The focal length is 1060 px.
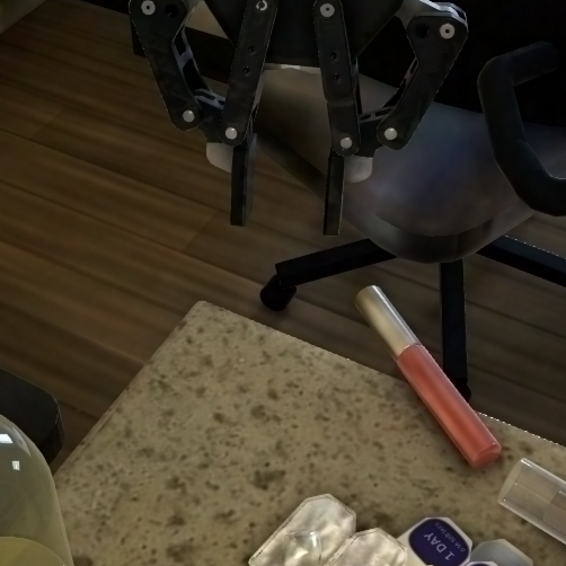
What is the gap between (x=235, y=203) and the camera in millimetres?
464

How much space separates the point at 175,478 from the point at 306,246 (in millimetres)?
1364

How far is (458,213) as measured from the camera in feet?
4.297

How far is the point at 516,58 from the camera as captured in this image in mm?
1264

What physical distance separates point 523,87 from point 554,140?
8.7 centimetres

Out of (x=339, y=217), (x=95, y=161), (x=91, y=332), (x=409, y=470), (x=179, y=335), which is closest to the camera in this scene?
(x=339, y=217)

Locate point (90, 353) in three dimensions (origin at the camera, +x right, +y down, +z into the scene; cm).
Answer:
(-30.8, 11.3, 170.1)

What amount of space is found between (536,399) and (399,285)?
0.310 metres

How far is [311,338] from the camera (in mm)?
1723

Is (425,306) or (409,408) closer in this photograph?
(409,408)

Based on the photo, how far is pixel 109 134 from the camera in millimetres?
2102

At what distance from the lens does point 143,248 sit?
1.872m

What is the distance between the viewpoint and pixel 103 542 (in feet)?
1.640

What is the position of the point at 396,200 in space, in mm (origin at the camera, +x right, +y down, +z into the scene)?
(141, -103, 1324)

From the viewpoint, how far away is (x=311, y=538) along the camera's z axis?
489mm

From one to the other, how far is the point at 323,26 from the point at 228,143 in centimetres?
6.6

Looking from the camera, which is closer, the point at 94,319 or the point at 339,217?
the point at 339,217
